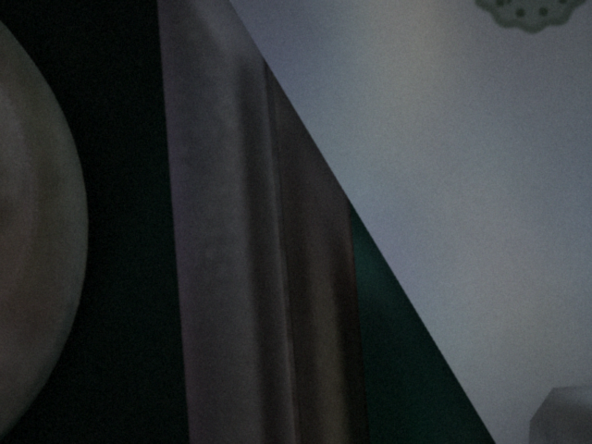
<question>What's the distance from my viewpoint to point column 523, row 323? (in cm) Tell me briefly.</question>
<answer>About 48.9 cm from the camera.</answer>
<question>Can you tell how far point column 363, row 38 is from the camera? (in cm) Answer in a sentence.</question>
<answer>The camera is 49.9 cm from point column 363, row 38.</answer>
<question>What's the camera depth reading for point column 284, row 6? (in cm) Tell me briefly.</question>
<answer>Somewhere near 50.0 cm.</answer>
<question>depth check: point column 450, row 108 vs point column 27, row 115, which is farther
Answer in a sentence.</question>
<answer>It would be point column 450, row 108.</answer>
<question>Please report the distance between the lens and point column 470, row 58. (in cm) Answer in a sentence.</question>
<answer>That's 49.8 cm.</answer>
